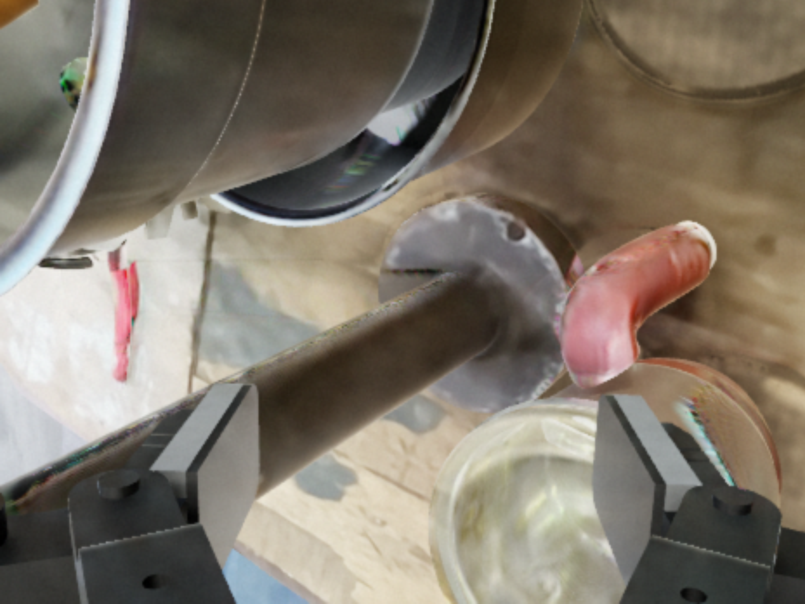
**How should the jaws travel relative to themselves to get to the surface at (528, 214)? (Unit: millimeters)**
Right: 41 mm, up: 9 mm, forward: 206 mm.

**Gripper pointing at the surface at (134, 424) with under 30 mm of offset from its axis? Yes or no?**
No.

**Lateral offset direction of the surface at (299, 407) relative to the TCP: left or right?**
Left.

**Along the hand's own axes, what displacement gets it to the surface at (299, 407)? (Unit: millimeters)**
Left: 38 mm, down: 28 mm, forward: 86 mm.

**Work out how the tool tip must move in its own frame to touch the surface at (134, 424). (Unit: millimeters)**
Left: 76 mm, down: 22 mm, forward: 58 mm.

